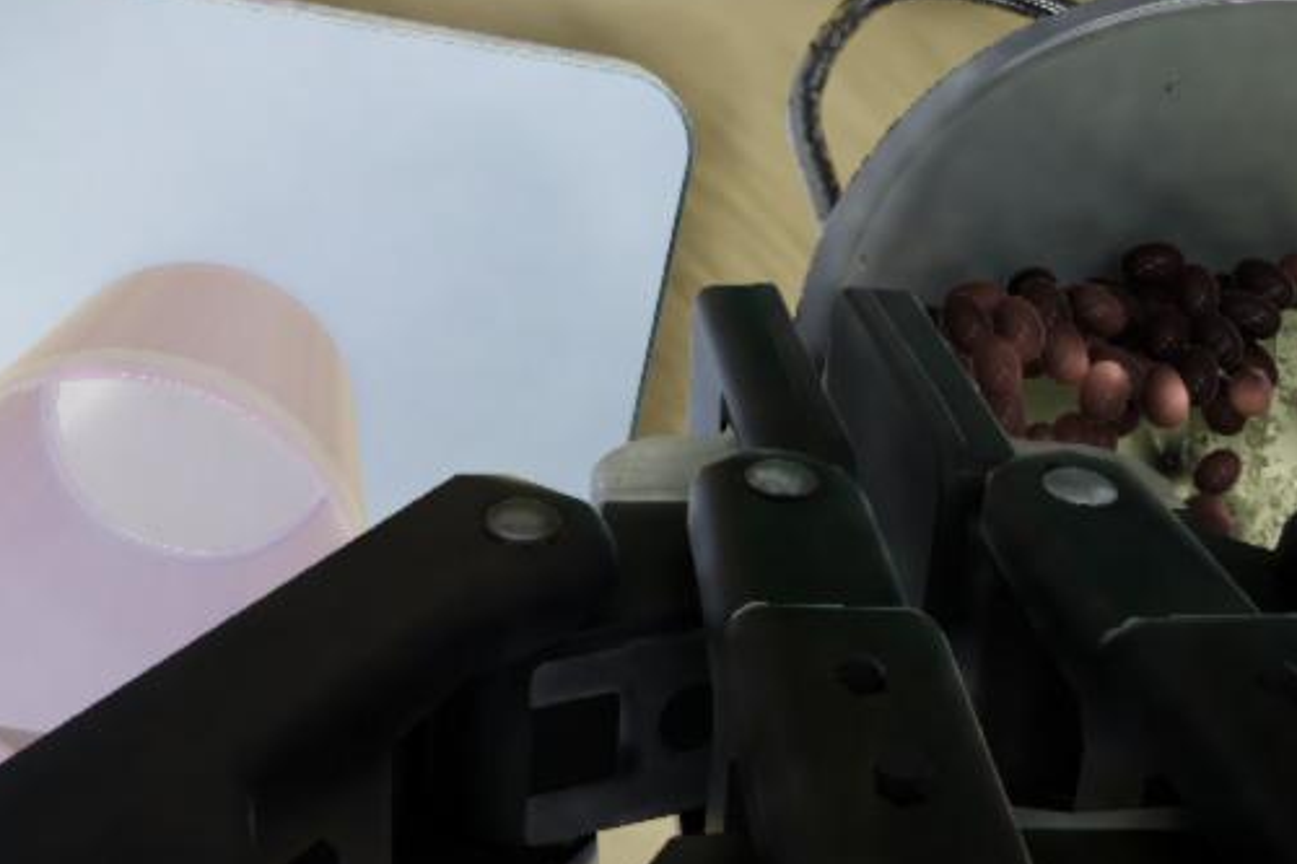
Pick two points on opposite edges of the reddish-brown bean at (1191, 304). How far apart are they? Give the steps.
True size ≈ 1.7 cm
Opposite edges: (1125, 252), (1242, 343)
Size in the image = √((1242 - 1125)² + (343 - 252)²) = 148 px
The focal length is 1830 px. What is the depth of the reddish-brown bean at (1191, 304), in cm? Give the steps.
Distance from the camera = focal length · true size / size in the image = 1830 · 1.7 / 148 = 21.0 cm
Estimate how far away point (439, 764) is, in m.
0.12
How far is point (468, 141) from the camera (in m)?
0.33
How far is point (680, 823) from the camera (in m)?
0.13
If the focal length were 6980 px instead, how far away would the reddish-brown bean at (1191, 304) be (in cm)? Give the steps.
Distance from the camera = focal length · true size / size in the image = 6980 · 1.7 / 148 = 80.2 cm
